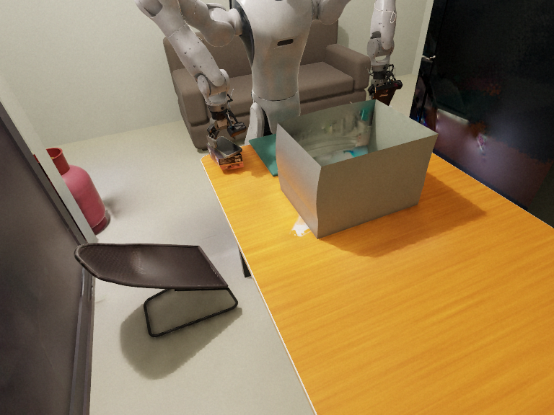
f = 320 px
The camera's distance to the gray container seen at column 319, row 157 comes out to 1.3 m.
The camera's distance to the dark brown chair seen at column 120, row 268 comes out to 1.4 m.
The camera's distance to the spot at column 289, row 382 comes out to 1.4 m.
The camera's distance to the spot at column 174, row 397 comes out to 1.4 m.
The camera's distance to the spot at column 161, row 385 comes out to 1.4 m.
